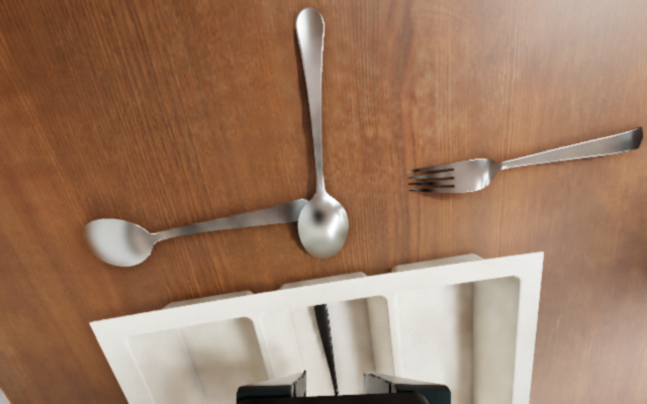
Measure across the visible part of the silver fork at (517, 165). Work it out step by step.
True size ≈ 18.0 cm
Edge pixels: (419, 184), (640, 143)
Size in the image = √((640 − 419)² + (184 − 143)²) = 225 px
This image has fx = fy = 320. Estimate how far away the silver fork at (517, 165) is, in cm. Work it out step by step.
Depth = focal length × true size ÷ size in the image = 320 × 18.0 ÷ 225 = 25.6 cm
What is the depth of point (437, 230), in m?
0.282
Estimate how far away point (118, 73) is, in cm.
22.8
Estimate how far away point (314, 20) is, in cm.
22.0
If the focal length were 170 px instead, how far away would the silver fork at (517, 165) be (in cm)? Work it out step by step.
Depth = focal length × true size ÷ size in the image = 170 × 18.0 ÷ 225 = 13.6 cm
